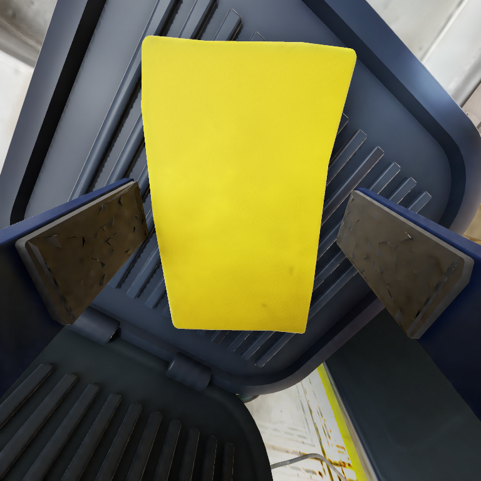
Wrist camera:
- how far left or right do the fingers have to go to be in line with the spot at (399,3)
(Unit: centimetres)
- Around 8.0 cm to the right.
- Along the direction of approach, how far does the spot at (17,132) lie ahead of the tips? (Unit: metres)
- 0.017 m or so.
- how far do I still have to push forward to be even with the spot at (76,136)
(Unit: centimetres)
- Roughly 2.2 cm ahead of the tips.
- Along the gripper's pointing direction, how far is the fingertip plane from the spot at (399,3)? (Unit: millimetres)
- 70 mm along the approach axis.
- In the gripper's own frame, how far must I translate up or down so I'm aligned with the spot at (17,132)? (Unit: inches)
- In the end effector's frame, the vertical correction needed to align with the spot at (17,132) is 1.2 in up.
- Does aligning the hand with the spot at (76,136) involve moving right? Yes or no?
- no
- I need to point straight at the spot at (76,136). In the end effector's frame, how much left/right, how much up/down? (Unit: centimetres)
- In the gripper's own frame, pointing the fingers straight at the spot at (76,136) calls for a shift of 7.9 cm to the left and 2.9 cm up.
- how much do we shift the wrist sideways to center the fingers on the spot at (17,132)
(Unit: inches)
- 4.0 in to the left to line up with the spot at (17,132).
